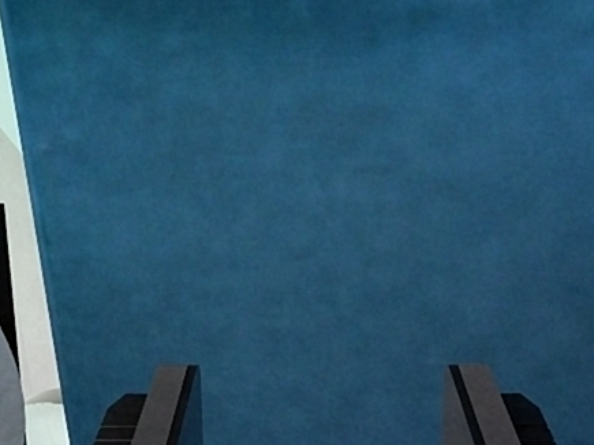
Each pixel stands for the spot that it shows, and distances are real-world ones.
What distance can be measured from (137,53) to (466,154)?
127 mm

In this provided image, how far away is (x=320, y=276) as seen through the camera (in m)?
0.38

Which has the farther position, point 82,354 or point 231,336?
point 82,354

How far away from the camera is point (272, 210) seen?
37.7 cm

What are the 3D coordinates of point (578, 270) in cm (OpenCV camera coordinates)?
(9.0, 1.6, 33.6)

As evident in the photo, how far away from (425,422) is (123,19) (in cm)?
18.2

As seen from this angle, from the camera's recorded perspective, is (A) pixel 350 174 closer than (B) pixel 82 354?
Yes

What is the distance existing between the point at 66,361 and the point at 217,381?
7.3 centimetres

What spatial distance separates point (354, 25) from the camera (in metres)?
0.34

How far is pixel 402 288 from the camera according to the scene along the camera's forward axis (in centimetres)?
36.5

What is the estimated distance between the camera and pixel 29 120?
412 mm

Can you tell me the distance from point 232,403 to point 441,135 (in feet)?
0.46

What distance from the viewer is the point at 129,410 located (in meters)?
0.17

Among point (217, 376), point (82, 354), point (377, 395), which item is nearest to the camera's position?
point (377, 395)

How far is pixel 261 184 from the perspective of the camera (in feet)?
1.23

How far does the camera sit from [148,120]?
38.8 cm

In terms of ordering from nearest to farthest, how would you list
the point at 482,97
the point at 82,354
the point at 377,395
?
the point at 482,97 → the point at 377,395 → the point at 82,354

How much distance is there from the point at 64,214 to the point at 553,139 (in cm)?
19.7

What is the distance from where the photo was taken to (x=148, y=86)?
384mm

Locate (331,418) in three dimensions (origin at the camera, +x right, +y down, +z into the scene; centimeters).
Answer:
(1.3, 7.3, 39.4)

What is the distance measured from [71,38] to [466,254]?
16.7 cm

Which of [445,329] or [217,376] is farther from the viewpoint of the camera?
[217,376]

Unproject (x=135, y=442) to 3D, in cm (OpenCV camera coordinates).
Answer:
(-2.3, 3.1, 15.0)
